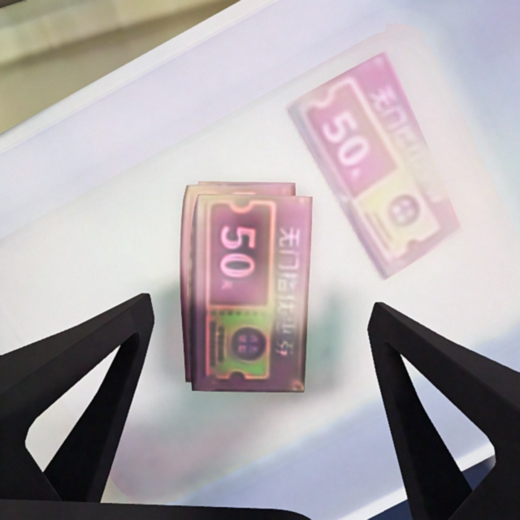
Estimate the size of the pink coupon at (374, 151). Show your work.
Actual size: about 12.7 cm
Opposite edges: (334, 77), (429, 251)
Size in the image = sqrt((429 - 334)^2 + (251 - 77)^2) = 198 px
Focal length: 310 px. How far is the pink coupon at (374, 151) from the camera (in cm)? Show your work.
Depth = focal length * actual size / size in the image = 310 * 12.7 / 198 = 19.9 cm
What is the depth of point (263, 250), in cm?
19.1
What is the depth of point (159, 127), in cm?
17.5
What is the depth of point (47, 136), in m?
0.14
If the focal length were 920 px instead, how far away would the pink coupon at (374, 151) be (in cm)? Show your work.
Depth = focal length * actual size / size in the image = 920 * 12.7 / 198 = 59.0 cm
